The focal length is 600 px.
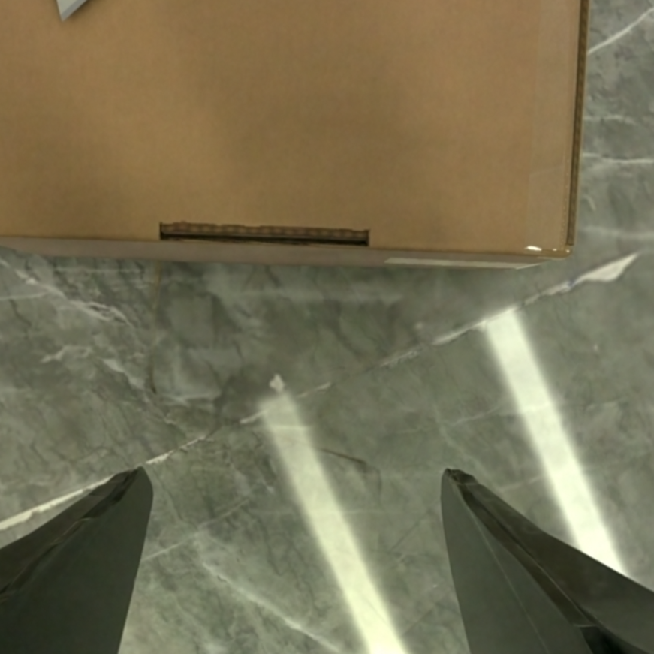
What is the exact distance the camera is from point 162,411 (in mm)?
240

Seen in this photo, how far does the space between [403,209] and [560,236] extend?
0.155 ft

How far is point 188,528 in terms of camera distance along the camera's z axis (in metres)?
0.241

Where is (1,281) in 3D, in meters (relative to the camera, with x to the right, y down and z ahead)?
(-0.129, -0.018, 0.236)

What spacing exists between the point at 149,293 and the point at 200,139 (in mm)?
82

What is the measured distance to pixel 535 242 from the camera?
18.0 centimetres

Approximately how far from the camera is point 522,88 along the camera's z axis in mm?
179

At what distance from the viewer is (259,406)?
0.241 meters

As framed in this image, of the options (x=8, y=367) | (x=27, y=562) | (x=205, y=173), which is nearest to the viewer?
(x=27, y=562)

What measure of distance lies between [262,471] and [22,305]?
0.380 ft

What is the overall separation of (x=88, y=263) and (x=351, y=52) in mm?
130

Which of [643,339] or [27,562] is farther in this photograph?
[643,339]

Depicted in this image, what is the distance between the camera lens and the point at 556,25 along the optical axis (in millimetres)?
179

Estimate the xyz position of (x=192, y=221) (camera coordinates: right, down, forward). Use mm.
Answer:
(-39, -31, 176)

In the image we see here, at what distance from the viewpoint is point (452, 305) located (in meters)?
0.243

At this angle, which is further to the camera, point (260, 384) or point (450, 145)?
point (260, 384)

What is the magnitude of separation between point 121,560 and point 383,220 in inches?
4.49

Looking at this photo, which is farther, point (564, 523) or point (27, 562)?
point (564, 523)

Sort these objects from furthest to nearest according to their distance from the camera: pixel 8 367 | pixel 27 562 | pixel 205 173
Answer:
pixel 8 367 > pixel 205 173 > pixel 27 562

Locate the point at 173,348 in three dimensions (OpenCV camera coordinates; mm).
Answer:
(-61, 9, 239)

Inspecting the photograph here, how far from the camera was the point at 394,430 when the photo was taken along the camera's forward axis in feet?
0.798

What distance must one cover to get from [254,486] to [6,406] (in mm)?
104

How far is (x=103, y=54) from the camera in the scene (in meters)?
0.175
